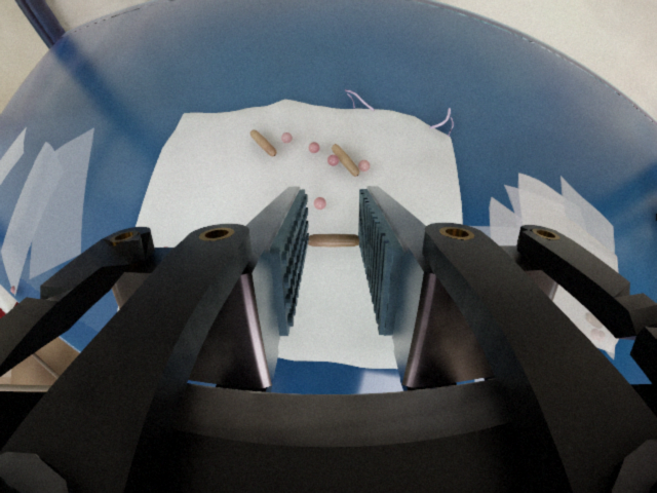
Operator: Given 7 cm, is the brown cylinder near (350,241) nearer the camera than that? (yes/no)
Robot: no
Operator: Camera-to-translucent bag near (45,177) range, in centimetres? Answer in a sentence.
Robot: The depth is 14.3 cm.
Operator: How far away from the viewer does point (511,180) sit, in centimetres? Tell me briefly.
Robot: 14.9 cm.
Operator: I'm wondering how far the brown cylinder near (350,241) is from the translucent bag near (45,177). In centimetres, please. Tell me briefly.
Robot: Roughly 23.9 cm.
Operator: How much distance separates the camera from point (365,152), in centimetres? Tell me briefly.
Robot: Somewhere near 15.1 cm.
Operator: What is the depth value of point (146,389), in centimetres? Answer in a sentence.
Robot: It's 1.5 cm away.
